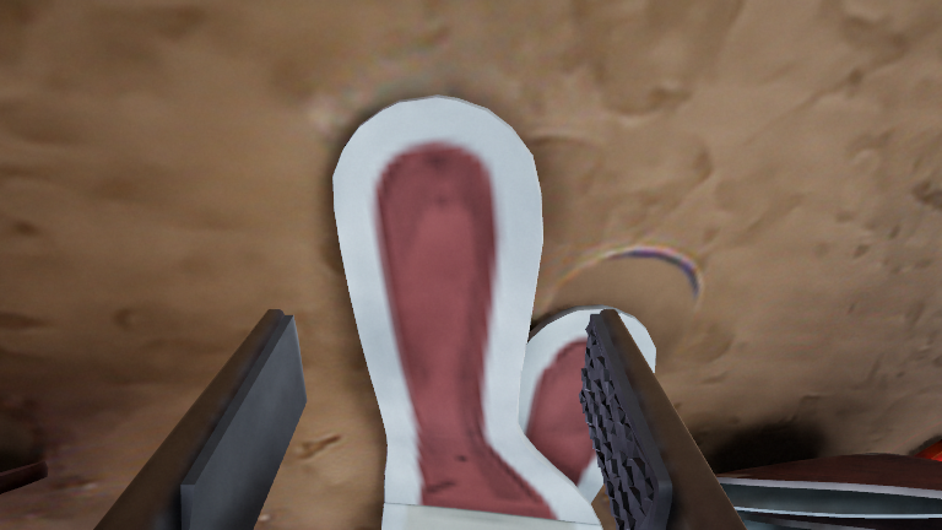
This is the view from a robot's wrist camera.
Question: How much lateral travel brings the tool tip in line with the insole at (407, 233)? I need it in centimeters. Return JSON. Use signs: + is right.
Answer: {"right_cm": -1.0}

Question: Quick one: gripper-relative move to the spot at (341, 414), all three components? I need it in centimeters. Return JSON. Use signs: + is right and down and forward.
Answer: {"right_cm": -3.9, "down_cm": 5.6, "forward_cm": 4.6}

Question: Along the tool's pointing axis, how far past the tip is the insole at (407, 233)? I need it in centimeters. Return JSON.
Answer: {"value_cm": 3.0}

